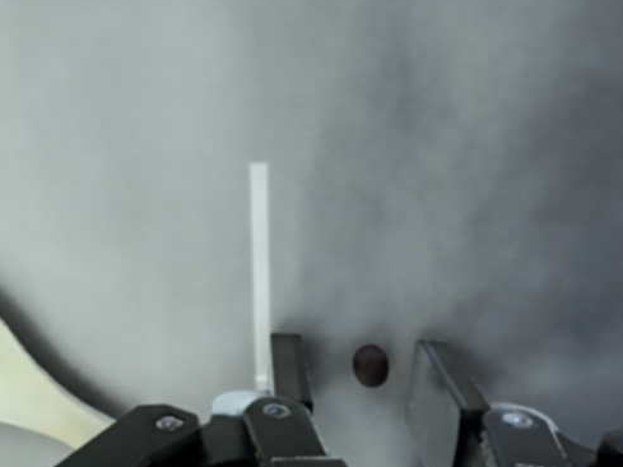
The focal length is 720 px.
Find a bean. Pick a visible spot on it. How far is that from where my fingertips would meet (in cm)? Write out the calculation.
Where the fingertips would meet: pixel (350, 376), depth ≈ 17.2 cm
Bean: pixel (368, 361), depth ≈ 16.6 cm
Ahead = object depth - fingertip depth = 16.6 - 17.2 = -0.6 cm
Right of the fingertips ≈ 0.3 cm
Down from the fingertips ≈ -0.4 cm
Total distance = √(ahead² + right² + down²) = √((-0.6)² + 0.3² + (-0.4)²) = 0.8 cm
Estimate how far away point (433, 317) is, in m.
0.17
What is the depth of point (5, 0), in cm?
13.7
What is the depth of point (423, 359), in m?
0.16
